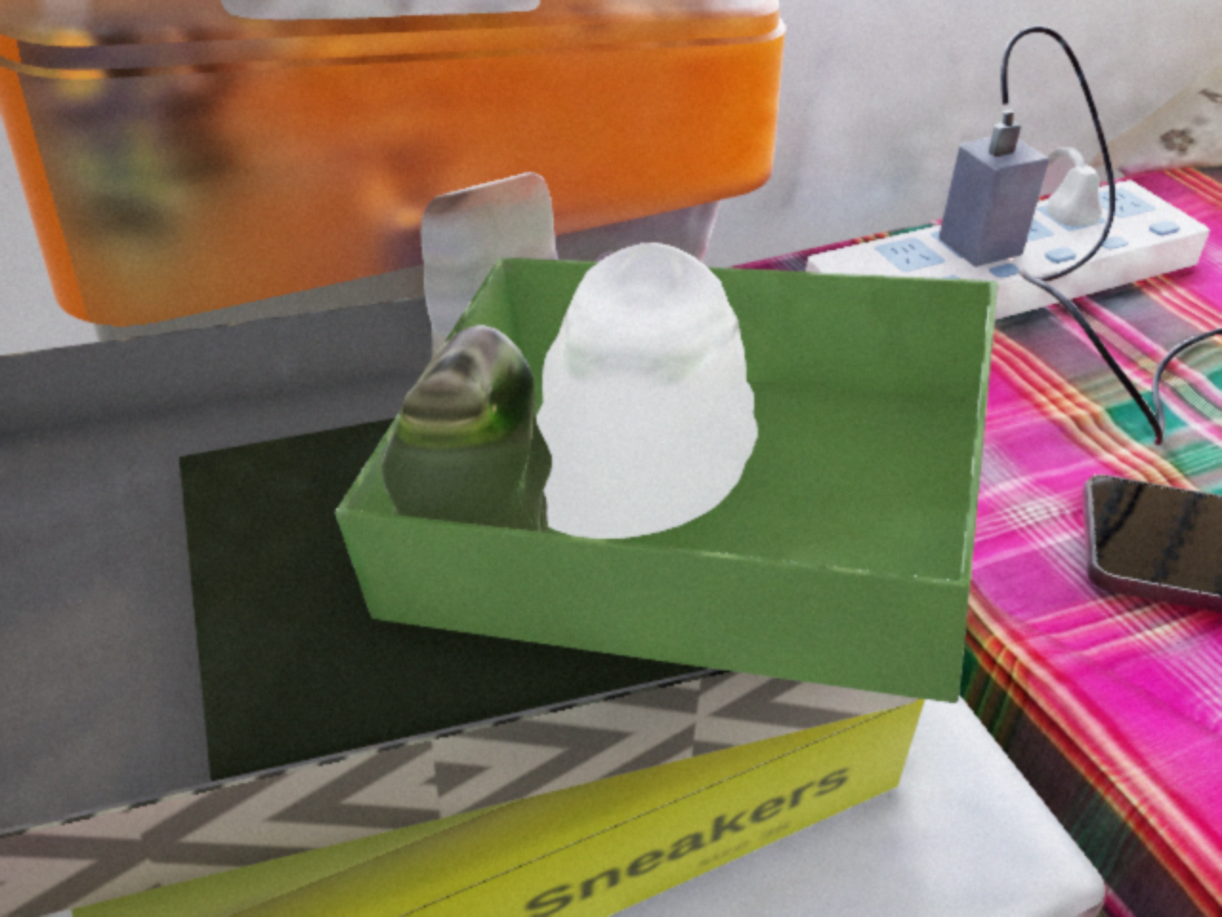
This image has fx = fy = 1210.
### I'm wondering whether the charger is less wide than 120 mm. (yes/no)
yes

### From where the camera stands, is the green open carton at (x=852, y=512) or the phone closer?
the green open carton

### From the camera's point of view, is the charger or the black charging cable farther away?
the charger

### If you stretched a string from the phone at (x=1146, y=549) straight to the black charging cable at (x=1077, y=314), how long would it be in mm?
~118 mm

